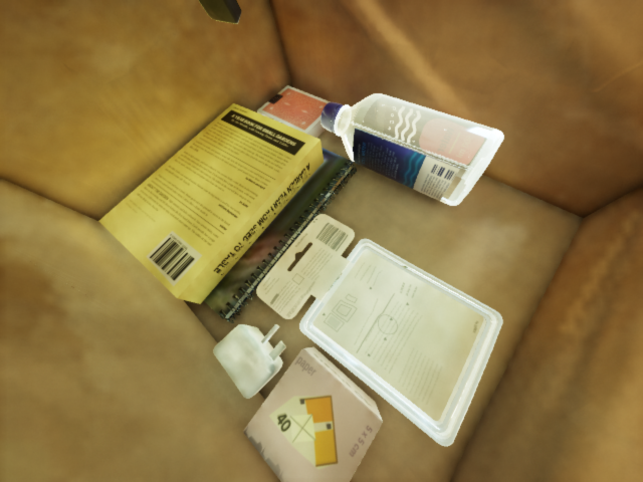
### Camera-wise, the empty bottle at (405, 130) or the small box at (333, 424), which is closer?
The small box.

### Please tell me the depth of the large blister pack as seen from the camera. [centimeters] No need to be exact. Don't use digits.
Seventeen centimetres.

### What length does the empty bottle at (405, 130) have? [centimeters] No need to be exact. Don't use digits.
Sixteen centimetres.

### Let me know the length of the yellow book at (208, 187). [centimeters] No need to be exact. Don't use digits.
Twenty centimetres.

### Please work out how wide the large blister pack is. [centimeters] No need to be exact. Don't use digits.
Ten centimetres.

### Distance between the empty bottle at (405, 130) and the white plug adapter at (246, 354) please
[centimeters] No need to be exact. Don't use digits.
Twenty-three centimetres.

